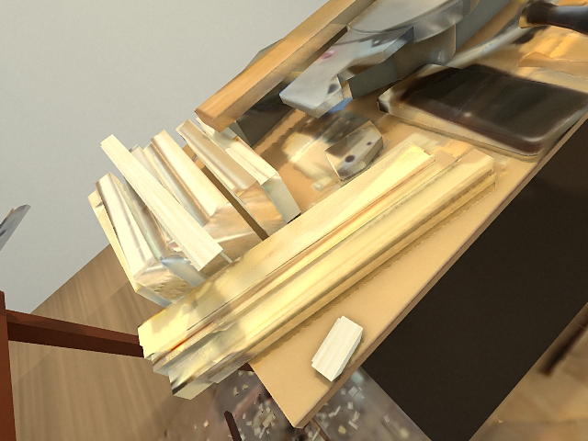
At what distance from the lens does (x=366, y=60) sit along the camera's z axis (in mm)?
356

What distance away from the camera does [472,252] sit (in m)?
1.048

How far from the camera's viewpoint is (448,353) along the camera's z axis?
0.914m

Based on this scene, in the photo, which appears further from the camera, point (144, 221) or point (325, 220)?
point (144, 221)

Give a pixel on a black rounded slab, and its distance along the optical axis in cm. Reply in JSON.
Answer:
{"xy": [515, 127], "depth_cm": 30.6}

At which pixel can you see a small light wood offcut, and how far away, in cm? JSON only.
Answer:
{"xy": [337, 347], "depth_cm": 25.7}

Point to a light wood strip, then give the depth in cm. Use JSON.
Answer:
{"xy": [185, 227], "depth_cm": 26.6}

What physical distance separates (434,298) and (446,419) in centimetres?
33.2

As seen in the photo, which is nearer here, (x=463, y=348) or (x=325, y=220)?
(x=325, y=220)

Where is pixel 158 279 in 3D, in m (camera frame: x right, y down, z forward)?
(-0.124, 0.054, 0.289)

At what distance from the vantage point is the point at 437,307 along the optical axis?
994mm

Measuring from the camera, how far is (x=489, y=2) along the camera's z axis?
428 millimetres

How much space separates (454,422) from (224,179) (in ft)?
2.954

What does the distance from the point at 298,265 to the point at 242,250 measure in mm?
72

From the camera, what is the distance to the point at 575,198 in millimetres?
1018

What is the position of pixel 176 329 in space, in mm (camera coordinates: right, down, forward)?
(-110, 102, 296)

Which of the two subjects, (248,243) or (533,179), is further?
(533,179)

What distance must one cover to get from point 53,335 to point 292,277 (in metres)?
0.332

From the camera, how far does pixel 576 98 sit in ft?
0.986

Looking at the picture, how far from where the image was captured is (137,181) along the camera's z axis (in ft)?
1.134
